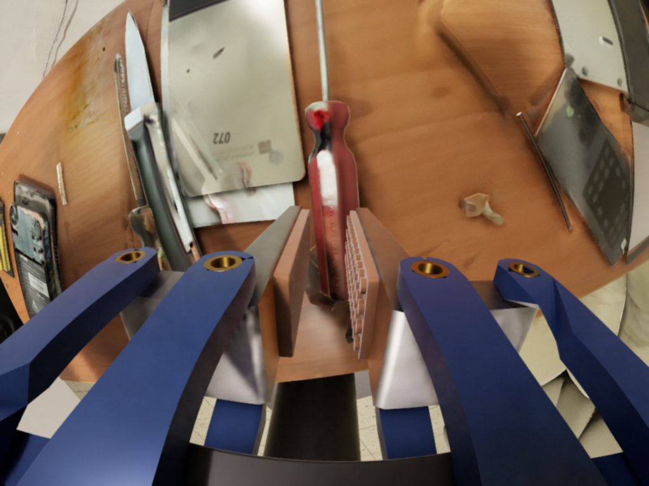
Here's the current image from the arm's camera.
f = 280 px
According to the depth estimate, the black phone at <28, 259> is 15 cm from the camera.
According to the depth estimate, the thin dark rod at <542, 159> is 12 cm from the camera.
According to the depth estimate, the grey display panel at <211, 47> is 11 cm from the camera.
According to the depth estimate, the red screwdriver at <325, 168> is 10 cm from the camera.
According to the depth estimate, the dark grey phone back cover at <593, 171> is 12 cm from the camera.
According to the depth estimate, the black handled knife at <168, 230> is 13 cm from the camera.
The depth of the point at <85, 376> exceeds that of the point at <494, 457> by 19 cm.
